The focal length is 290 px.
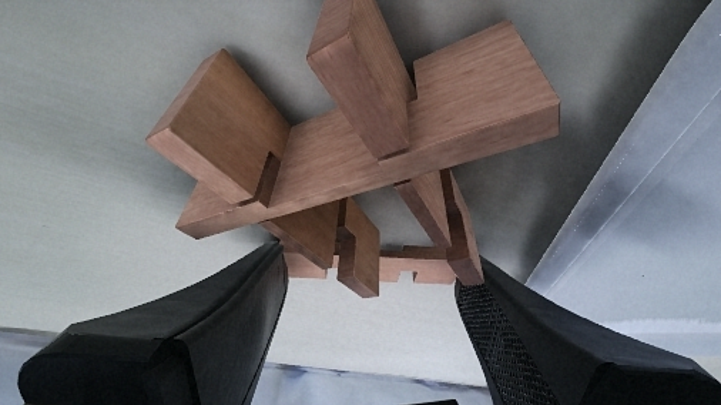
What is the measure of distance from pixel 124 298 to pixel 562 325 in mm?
238

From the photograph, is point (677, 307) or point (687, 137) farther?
point (677, 307)

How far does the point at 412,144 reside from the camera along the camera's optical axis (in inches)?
1.72

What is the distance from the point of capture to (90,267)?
0.495 ft

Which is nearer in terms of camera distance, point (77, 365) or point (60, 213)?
point (77, 365)

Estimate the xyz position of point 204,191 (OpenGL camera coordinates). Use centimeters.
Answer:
(-3.6, 0.3, -6.8)

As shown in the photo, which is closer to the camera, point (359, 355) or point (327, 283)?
point (327, 283)

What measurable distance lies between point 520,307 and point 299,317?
0.16 metres

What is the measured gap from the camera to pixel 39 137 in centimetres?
7.9

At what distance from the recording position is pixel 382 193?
91 millimetres

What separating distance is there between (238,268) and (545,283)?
10.9cm

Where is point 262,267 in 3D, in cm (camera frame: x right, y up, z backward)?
(-3.1, -2.1, -9.4)

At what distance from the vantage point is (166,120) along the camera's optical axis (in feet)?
0.15

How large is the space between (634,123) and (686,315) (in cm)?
18.1

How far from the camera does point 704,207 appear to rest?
83 mm

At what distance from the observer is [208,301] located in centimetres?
7.2

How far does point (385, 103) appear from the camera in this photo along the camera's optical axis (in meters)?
0.04
